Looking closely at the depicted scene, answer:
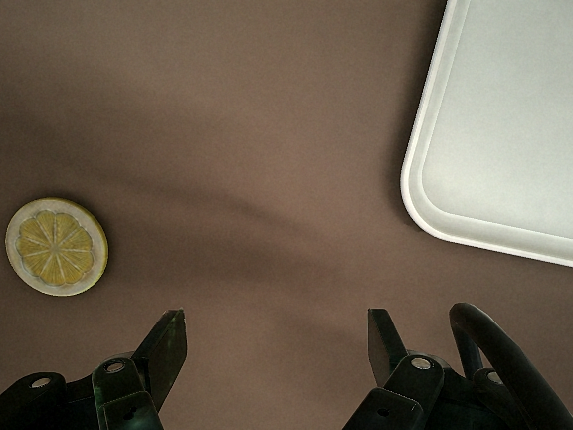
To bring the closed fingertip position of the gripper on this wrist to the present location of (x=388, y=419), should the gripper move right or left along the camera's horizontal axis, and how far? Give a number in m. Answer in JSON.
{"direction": "right", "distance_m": 0.024}

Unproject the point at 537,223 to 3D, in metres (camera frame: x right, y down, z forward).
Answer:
(0.138, 0.005, 0.207)

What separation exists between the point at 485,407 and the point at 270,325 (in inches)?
5.71

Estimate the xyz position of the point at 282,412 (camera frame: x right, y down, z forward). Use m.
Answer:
(-0.003, 0.126, 0.238)

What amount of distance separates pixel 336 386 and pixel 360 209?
0.113m

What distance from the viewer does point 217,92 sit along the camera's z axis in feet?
0.655

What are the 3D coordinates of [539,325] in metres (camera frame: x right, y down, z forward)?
(0.150, 0.066, 0.224)

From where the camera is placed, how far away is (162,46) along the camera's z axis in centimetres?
19.5

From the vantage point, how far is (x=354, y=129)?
0.203m

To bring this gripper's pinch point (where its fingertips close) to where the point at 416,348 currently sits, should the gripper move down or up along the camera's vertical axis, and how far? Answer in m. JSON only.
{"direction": "down", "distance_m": 0.034}

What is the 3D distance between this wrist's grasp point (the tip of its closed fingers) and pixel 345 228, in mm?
75

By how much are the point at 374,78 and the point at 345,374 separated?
17.4cm

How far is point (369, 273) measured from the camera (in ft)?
0.718

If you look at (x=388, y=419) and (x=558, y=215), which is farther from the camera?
(x=558, y=215)

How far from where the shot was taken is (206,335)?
0.228 meters

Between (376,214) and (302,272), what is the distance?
54 millimetres

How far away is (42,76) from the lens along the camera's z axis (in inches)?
7.83

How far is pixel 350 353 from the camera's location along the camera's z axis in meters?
0.229

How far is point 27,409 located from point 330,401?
18.4 centimetres

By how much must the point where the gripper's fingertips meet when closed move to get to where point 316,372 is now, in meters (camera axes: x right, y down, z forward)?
(0.021, 0.051, 0.071)

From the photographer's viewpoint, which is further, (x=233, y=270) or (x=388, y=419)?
(x=233, y=270)

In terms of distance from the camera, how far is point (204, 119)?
203 millimetres

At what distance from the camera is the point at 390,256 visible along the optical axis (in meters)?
0.217
